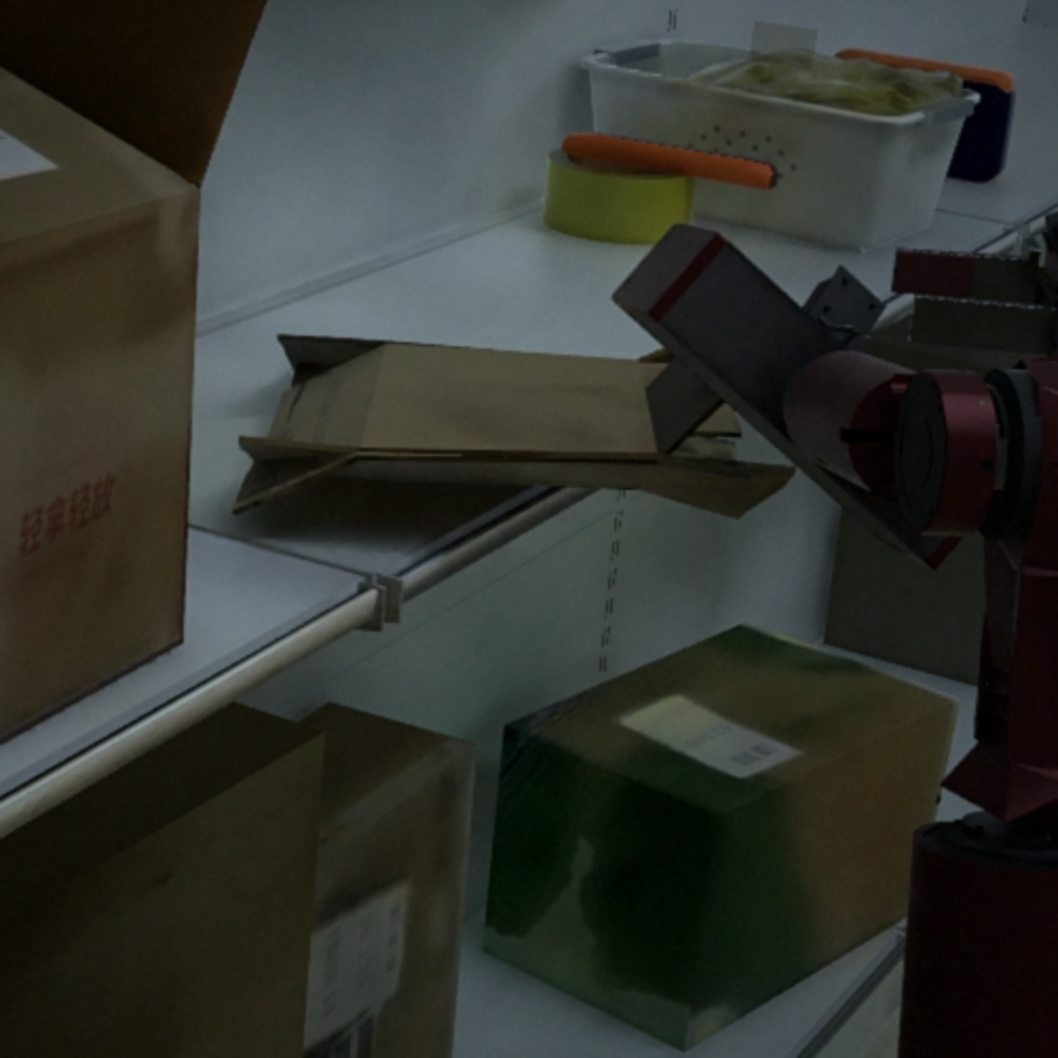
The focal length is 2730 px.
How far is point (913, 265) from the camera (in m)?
1.49
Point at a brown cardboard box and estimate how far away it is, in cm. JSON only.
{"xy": [417, 393], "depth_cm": 130.9}
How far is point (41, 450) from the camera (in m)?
0.99
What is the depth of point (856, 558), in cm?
264.0
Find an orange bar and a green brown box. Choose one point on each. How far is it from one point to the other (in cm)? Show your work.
Orange bar: at (602, 150), depth ≈ 183.7 cm
Green brown box: at (702, 837), depth ≈ 188.6 cm
Difference in the image plane ≈ 47.4 cm
Depth difference = 188.6 − 183.7 = 4.9 cm
Total distance = √(difference in the image plane² + depth difference²) = √(47.4² + 4.9²) = 47.7 cm
